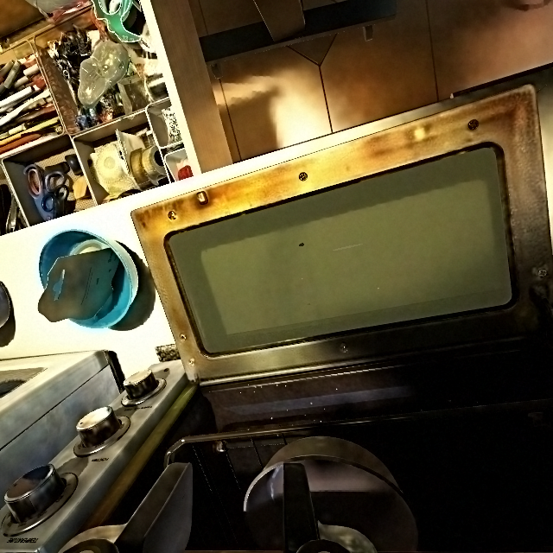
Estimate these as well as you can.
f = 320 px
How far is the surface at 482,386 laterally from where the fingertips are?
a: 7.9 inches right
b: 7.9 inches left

a

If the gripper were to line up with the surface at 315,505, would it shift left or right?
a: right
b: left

a

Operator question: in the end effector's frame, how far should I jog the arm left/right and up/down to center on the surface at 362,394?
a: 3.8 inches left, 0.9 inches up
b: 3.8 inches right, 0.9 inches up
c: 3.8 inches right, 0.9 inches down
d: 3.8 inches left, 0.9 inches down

c

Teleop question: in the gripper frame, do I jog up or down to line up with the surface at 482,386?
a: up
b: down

b

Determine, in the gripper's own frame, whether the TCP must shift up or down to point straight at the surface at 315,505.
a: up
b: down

b

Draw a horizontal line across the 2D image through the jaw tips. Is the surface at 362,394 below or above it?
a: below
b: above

b

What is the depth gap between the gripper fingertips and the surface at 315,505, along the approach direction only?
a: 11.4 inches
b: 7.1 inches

b

